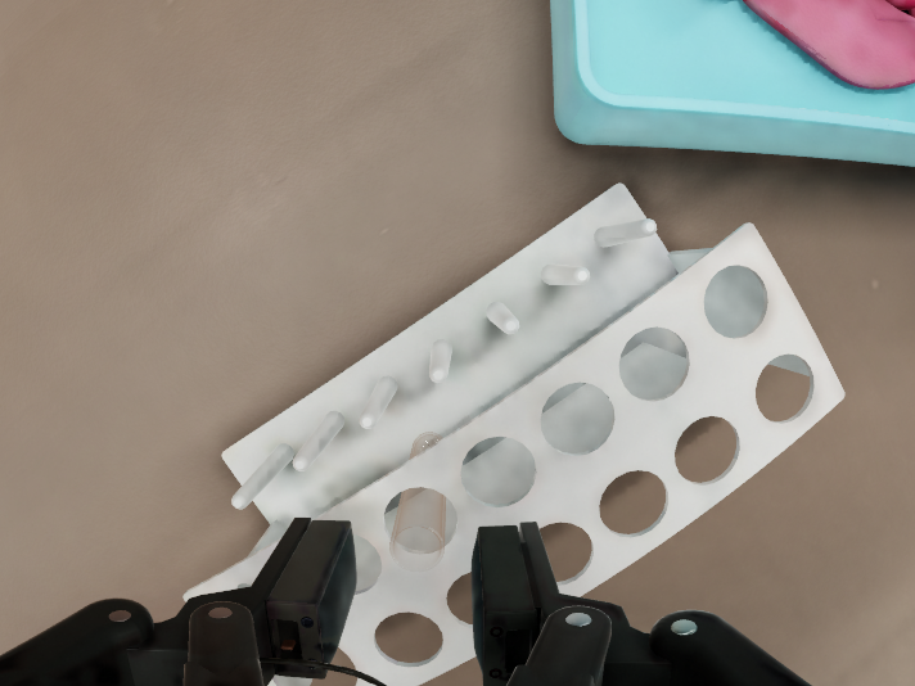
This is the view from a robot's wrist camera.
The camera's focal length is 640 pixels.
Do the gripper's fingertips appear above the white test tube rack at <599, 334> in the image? no
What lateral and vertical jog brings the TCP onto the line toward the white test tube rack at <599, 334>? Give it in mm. 52 mm right and 58 mm up
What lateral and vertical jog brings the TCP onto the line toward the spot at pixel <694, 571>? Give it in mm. 129 mm right and 72 mm down
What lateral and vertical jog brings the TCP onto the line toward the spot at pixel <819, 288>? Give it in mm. 187 mm right and 67 mm up
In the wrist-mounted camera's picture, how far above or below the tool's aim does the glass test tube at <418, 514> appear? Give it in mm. 8 mm up
